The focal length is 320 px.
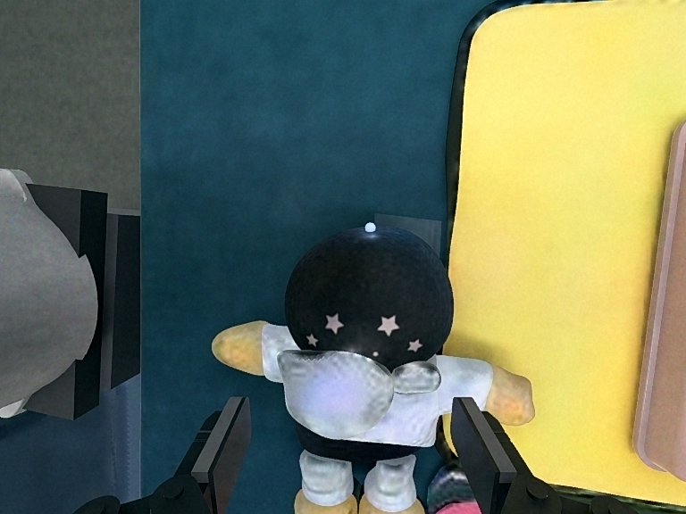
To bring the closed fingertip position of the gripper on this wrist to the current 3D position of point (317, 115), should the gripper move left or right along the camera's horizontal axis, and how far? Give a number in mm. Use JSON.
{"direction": "left", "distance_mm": 20}

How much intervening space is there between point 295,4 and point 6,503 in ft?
1.689

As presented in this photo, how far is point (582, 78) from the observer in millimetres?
181

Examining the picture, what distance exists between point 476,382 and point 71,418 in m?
0.286

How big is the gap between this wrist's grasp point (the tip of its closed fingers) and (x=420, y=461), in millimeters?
119

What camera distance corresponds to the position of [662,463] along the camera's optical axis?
0.574ft

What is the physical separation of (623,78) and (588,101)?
2.1cm

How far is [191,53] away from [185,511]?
256mm

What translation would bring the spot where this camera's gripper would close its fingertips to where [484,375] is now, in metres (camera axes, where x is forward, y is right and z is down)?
(0.025, 0.070, -0.004)

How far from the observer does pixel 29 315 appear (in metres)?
0.195

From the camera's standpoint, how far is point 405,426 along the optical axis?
6.10 inches

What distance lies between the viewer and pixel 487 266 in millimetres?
197

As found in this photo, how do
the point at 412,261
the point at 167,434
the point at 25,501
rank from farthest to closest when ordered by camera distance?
the point at 25,501 > the point at 167,434 > the point at 412,261

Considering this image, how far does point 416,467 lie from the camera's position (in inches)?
8.60

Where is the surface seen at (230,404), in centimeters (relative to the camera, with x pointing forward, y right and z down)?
(12.5, -4.4, 5.8)

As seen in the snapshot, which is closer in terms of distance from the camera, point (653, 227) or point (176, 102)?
point (653, 227)

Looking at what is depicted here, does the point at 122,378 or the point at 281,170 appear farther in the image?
the point at 122,378

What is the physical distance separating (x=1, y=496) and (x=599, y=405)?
0.518m

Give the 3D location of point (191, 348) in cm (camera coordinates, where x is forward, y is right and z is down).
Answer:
(23.8, -11.3, 6.8)

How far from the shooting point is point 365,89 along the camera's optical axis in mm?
204

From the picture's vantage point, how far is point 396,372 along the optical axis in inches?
5.68

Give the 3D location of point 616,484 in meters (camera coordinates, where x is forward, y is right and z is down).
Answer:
(0.196, 0.169, 0.140)

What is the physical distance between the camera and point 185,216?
230mm

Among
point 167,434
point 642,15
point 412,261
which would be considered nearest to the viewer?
point 412,261

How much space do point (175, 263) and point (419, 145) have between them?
0.190 m

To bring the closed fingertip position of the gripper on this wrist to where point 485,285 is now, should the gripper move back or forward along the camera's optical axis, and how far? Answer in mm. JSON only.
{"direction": "forward", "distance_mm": 58}

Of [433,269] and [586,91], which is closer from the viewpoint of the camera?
[433,269]
